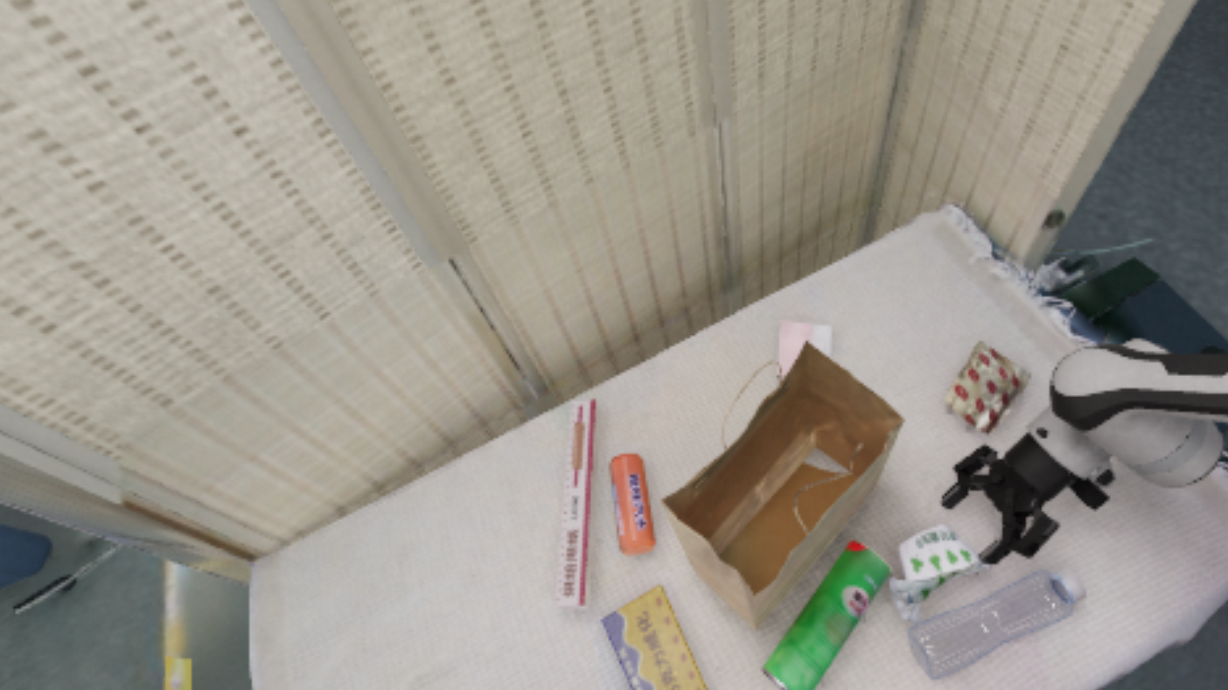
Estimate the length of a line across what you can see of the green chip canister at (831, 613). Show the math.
True size: about 20.8 cm
Edge pixels: (780, 689), (874, 553)
Size in the image = sqrt((874 - 780)^2 + (689 - 553)^2) = 165 px
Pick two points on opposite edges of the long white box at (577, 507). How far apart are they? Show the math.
True size: about 30.7 cm
Edge pixels: (572, 611), (583, 401)
Size in the image = sqrt((583 - 572)^2 + (611 - 401)^2) = 210 px
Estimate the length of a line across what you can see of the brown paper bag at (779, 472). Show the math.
True size: about 33.3 cm
Edge pixels: (695, 574), (857, 379)
Size in the image = sqrt((857 - 695)^2 + (574 - 379)^2) = 254 px
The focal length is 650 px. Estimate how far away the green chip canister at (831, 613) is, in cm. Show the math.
Distance from the camera = focal length * true size / size in the image = 650 * 20.8 / 165 = 81.9 cm
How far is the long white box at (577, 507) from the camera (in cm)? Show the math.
Distance from the camera = focal length * true size / size in the image = 650 * 30.7 / 210 = 95.0 cm
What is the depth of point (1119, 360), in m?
0.67
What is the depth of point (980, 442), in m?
1.01
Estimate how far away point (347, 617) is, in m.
0.95
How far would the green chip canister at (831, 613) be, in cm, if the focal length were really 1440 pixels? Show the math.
Distance from the camera = focal length * true size / size in the image = 1440 * 20.8 / 165 = 181.5 cm
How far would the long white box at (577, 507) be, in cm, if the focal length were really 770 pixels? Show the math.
Distance from the camera = focal length * true size / size in the image = 770 * 30.7 / 210 = 112.6 cm
